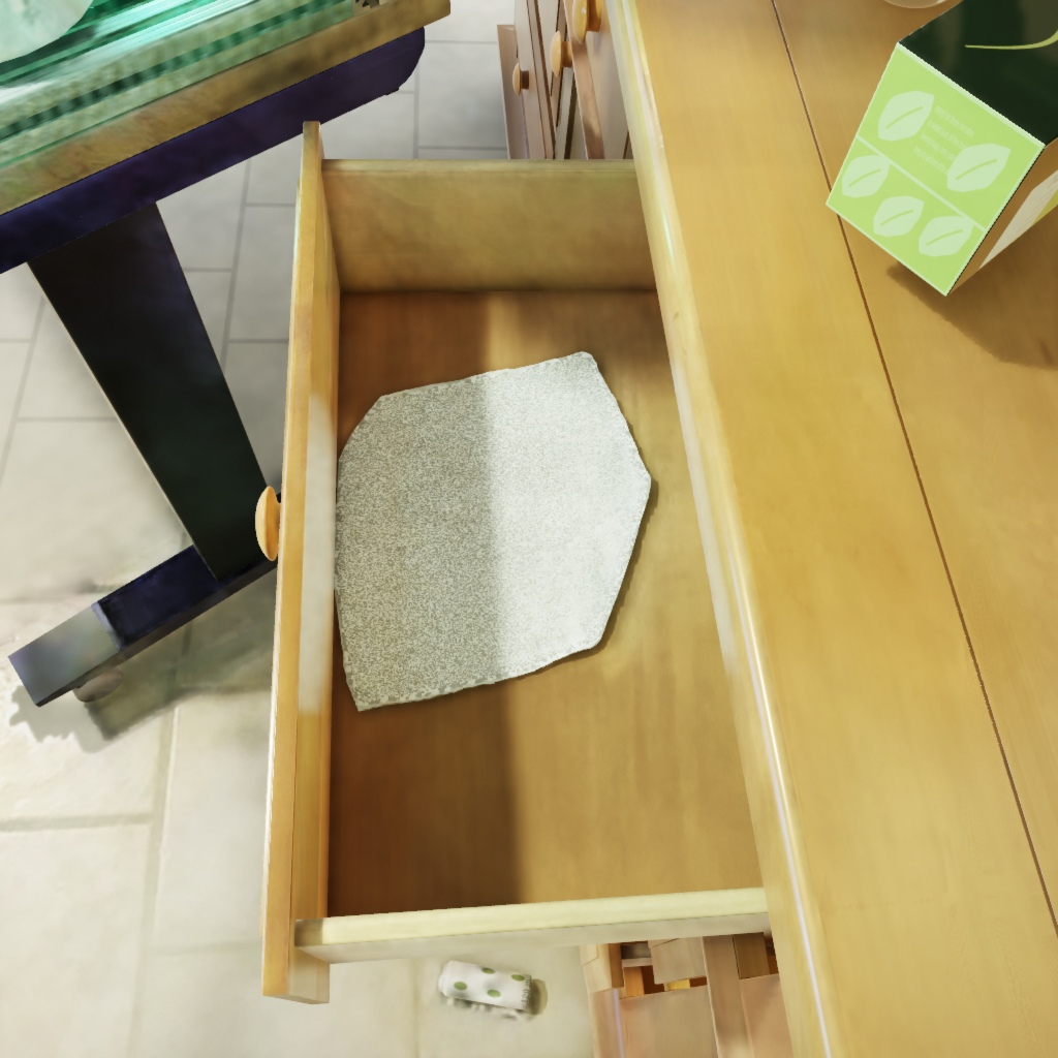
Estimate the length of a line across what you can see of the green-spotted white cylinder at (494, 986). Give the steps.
True size ≈ 9.9 cm
Edge pixels: (442, 977), (529, 992)
Apparent size = √((529 - 442)² + (992 - 977)²) = 88 px
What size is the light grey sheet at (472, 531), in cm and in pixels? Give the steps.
True size ≈ 22.2 cm
Edge pixels: (334, 562), (648, 493)
Apparent size = √((648 - 334)² + (562 - 493)²) = 321 px
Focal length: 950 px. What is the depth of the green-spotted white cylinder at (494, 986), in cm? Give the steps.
Depth = focal length × true size / apparent size = 950 × 9.9 / 88 = 106.9 cm
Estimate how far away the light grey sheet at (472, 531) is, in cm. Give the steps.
Depth = focal length × true size / apparent size = 950 × 22.2 / 321 = 65.7 cm
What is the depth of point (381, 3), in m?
0.68
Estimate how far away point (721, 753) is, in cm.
59.6
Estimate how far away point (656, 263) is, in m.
0.48
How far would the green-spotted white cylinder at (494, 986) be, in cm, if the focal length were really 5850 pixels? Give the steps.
Depth = focal length × true size / apparent size = 5850 × 9.9 / 88 = 658.1 cm
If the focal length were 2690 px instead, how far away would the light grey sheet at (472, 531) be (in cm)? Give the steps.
Depth = focal length × true size / apparent size = 2690 × 22.2 / 321 = 186.0 cm
